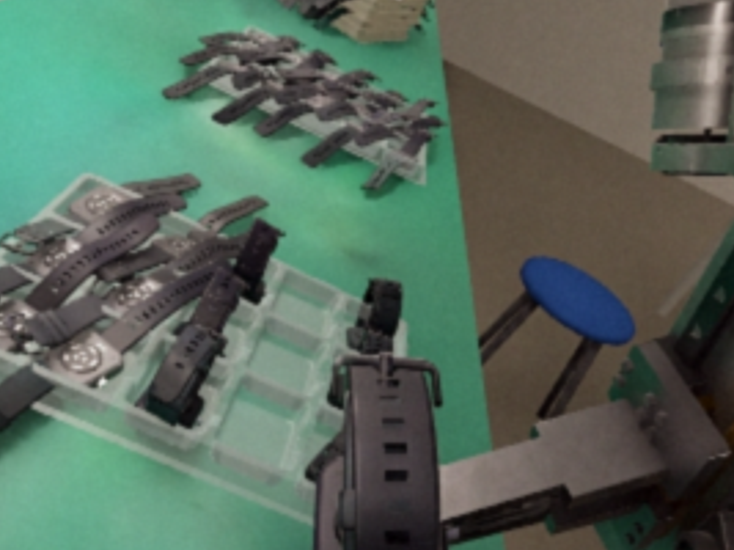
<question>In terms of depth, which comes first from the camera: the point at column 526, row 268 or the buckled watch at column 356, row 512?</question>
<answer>the buckled watch at column 356, row 512</answer>
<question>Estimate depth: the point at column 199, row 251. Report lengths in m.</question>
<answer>roughly 0.56m</answer>
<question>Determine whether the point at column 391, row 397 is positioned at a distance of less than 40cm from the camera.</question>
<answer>yes</answer>
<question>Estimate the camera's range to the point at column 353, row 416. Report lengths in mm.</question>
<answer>roughly 169mm</answer>
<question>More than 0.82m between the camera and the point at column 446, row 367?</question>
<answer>no</answer>
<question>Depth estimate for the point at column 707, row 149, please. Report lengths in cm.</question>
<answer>roughly 53cm</answer>
